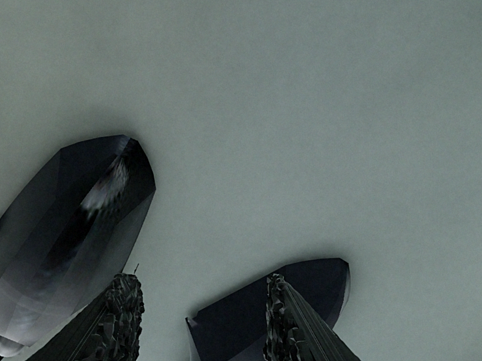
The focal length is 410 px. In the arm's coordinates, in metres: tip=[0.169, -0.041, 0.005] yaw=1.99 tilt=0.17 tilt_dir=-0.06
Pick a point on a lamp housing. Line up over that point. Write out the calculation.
Lamp housing: pixel (81, 188)
Where the gripper would land: (214, 200)
Gap right in the picture ≈ -0.035 m
Gap up in the picture ≈ 0.012 m
Picture right, in the arm's axes = (cos(yaw), sin(yaw)) = (cos(1.99), sin(1.99)) = (-0.407, 0.913)
Picture up, in the arm's axes = (-sin(yaw), cos(yaw)) = (-0.913, -0.407)
Move = gap right · picture right + gap up · picture up = -0.035 · (-0.407, 0.913) + 0.012 · (-0.913, -0.407) = (0.003, -0.037) m
Target = tip + move = (0.169, -0.041) + (0.003, -0.037) = (0.172, -0.078) m
Distance to move = √(0.003² + (-0.037)²) = 0.037 m
Already lined up (within 0.02 m)? 0.037 ≥ 0.02, so no
